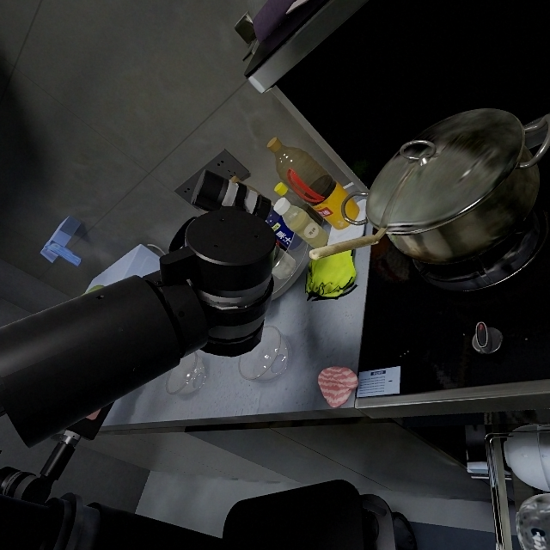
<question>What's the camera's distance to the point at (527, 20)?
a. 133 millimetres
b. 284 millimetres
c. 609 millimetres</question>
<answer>c.</answer>
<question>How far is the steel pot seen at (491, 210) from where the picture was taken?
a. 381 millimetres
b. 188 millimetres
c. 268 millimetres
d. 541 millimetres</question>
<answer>d.</answer>
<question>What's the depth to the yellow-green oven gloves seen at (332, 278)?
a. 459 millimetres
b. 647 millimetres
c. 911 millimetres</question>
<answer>c.</answer>
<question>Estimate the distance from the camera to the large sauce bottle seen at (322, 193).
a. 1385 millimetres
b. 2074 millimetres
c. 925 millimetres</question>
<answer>c.</answer>
